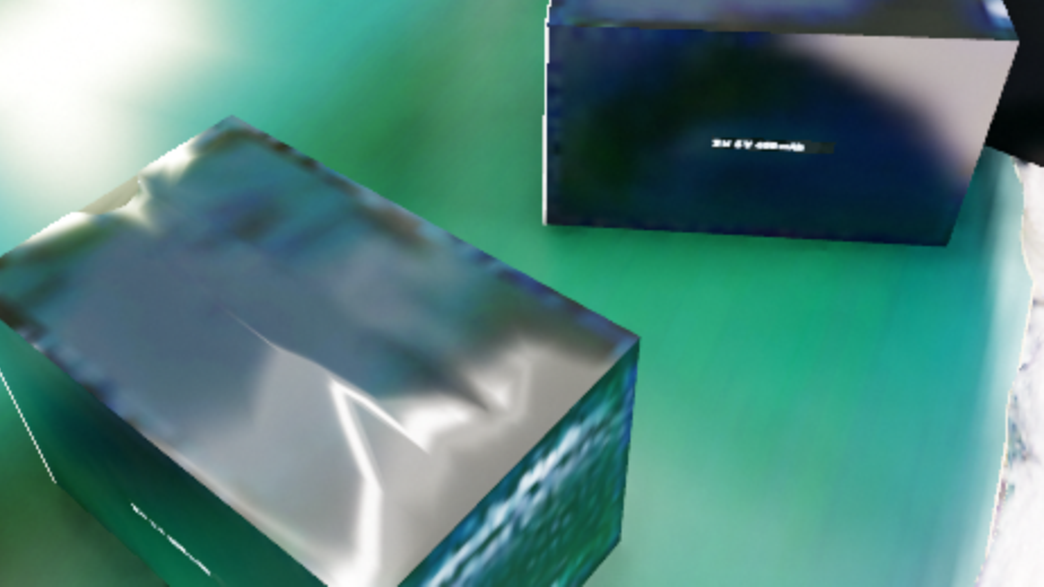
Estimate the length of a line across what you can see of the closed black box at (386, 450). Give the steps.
Real span ≈ 13.7 cm
Endpoints: (13, 248), (598, 566)
Apparent span = √((598 − 13)² + (566 − 248)²) = 666 px
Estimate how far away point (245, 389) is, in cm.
19.5
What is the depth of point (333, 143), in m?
0.363
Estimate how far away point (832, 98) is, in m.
0.284
